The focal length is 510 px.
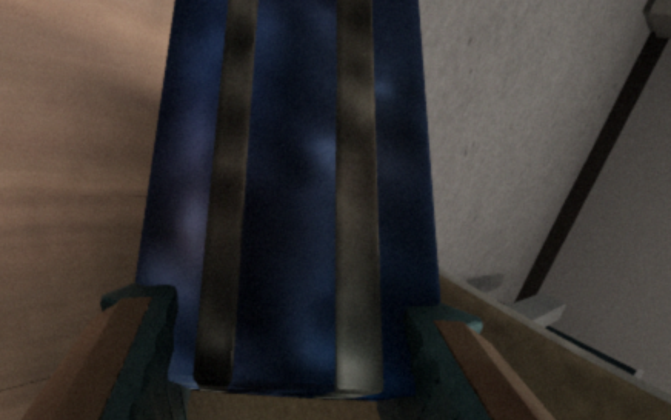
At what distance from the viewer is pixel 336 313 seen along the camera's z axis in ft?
0.293

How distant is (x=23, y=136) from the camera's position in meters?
0.268

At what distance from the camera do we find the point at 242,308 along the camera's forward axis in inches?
3.40

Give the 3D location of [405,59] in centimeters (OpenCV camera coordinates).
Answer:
(1.4, -3.2, 11.6)

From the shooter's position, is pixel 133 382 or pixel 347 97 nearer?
pixel 133 382

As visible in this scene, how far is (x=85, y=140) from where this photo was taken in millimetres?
299

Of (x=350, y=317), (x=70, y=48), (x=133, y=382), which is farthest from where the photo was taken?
(x=70, y=48)

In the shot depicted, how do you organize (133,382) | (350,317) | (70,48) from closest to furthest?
1. (133,382)
2. (350,317)
3. (70,48)

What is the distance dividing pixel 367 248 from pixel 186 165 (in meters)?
0.037

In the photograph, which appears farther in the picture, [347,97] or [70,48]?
[70,48]

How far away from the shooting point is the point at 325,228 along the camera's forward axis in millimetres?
96

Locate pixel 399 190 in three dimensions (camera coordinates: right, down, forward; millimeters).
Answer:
(12, -4, 102)

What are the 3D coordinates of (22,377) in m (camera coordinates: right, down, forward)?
(-0.221, 0.118, 0.324)

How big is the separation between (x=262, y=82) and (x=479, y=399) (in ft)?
0.233

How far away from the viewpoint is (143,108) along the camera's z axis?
32.5 centimetres

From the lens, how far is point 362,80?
11.0 cm

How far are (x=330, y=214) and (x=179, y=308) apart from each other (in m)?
0.033

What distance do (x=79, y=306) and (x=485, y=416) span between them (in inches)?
13.39

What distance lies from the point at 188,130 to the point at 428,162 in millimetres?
48

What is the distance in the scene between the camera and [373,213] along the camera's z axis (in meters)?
0.098

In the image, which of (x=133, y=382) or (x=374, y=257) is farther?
(x=374, y=257)

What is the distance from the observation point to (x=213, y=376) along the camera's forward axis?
80mm

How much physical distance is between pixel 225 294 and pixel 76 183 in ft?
0.872
